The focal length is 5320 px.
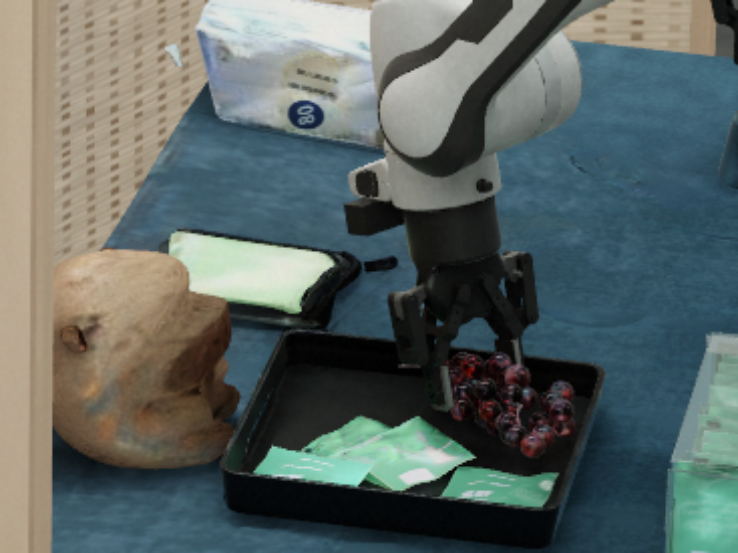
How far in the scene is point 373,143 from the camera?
481.5 centimetres

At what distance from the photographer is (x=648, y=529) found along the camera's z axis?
4.162 m

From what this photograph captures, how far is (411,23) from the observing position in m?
4.195

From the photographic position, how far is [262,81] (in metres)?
4.836

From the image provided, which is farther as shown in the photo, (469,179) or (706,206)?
(706,206)

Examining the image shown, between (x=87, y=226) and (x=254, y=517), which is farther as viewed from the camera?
(x=87, y=226)

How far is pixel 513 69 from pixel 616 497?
1.245ft

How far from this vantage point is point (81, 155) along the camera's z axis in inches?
218.79

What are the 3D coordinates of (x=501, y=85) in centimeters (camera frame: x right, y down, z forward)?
(10.1, -14.6, 406.2)

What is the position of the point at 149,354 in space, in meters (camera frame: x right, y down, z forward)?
(-0.173, 0.062, 4.195)

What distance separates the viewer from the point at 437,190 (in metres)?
4.223

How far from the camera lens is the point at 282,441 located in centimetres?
426.4

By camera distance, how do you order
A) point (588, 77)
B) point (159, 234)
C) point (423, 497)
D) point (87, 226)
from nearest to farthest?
point (423, 497) → point (159, 234) → point (588, 77) → point (87, 226)

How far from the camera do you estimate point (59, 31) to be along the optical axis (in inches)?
215.16

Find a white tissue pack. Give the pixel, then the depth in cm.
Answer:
(272,59), 482.6 cm

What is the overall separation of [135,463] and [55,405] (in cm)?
8.0

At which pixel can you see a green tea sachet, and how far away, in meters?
(407, 463), 4.218 meters

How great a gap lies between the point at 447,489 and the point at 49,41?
1.326m

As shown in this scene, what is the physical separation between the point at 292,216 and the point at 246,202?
4.9 centimetres
